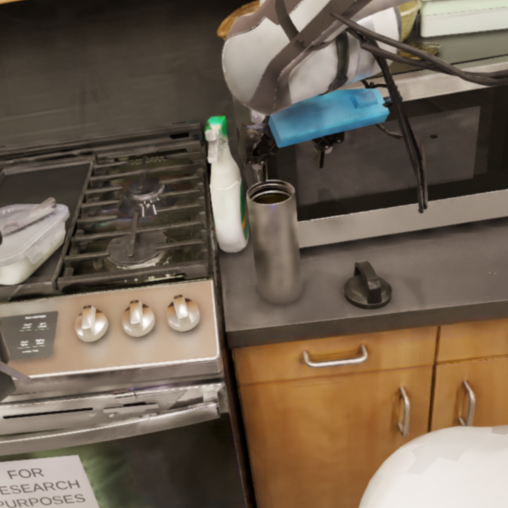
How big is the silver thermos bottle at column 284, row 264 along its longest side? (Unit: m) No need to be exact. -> 0.21 metres
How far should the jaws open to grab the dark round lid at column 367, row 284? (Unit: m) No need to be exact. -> 0.07 metres
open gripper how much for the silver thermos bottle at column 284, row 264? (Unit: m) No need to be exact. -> 0.07 metres
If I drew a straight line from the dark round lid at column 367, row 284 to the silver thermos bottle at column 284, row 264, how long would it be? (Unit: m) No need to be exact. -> 0.13 metres
